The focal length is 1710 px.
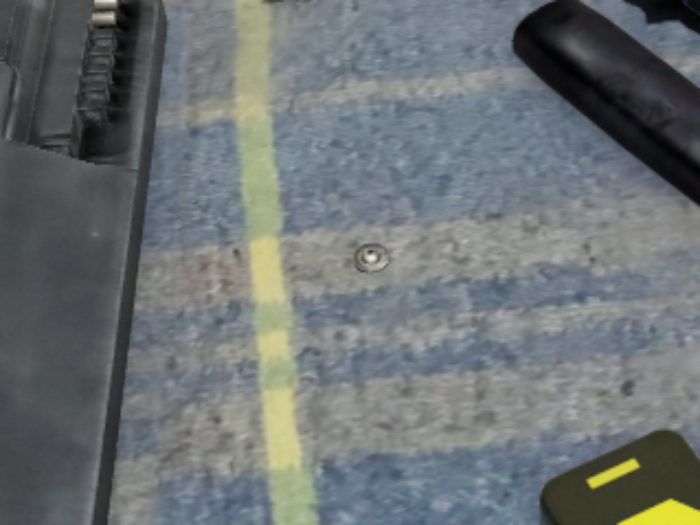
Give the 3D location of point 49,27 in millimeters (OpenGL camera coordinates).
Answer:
(-140, 110, -810)

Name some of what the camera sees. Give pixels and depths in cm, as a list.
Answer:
- black rounded bar [637,115]: 75.7 cm

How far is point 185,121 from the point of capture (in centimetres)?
81.1

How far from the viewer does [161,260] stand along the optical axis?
2.480ft

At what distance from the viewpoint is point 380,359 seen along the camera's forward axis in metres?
0.707

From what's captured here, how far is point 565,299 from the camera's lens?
71.7 cm

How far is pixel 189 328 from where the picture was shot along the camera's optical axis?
2.393 ft

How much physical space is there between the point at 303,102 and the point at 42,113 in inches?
4.78

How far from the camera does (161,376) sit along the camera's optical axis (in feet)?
2.343

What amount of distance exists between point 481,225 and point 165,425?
0.163 m

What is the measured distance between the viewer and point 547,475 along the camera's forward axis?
0.662 metres

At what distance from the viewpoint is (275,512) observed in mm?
665

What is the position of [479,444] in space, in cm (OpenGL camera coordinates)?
(5.1, -7.2, -67.4)
